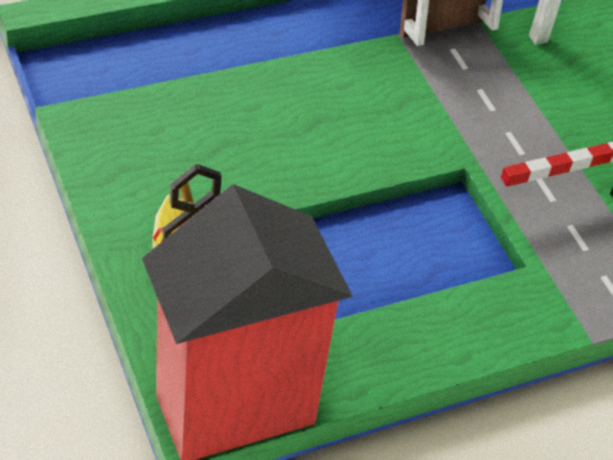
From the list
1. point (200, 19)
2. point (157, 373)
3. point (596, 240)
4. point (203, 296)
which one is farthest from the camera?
point (200, 19)

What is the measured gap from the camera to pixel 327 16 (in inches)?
35.50

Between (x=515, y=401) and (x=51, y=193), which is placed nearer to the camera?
(x=515, y=401)

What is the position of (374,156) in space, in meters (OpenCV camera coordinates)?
(0.041, -0.045, 0.792)

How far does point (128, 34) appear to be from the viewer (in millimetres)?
871

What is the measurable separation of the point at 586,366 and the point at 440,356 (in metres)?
0.09

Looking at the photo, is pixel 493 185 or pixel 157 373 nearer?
pixel 157 373

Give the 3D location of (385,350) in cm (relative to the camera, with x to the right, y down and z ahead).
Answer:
(4.3, 6.5, 70.1)

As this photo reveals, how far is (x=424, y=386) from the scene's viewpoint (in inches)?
27.10

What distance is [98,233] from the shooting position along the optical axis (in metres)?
0.73

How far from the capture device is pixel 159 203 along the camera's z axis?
2.467 feet

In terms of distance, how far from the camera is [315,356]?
0.61 metres

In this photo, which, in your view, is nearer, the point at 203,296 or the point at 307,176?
the point at 203,296

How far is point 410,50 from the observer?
2.814 ft

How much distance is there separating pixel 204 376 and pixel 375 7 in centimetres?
40.4

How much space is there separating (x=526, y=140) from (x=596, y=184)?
0.05 meters

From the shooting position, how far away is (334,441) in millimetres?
686

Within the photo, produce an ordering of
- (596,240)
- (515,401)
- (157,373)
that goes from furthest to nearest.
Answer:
(596,240) → (515,401) → (157,373)

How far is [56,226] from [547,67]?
33.8 centimetres

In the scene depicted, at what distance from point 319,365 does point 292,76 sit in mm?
265

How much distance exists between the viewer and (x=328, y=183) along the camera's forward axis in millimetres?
775

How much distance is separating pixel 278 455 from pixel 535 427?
0.476 ft

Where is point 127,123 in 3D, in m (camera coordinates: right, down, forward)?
(-0.109, -0.065, 0.791)
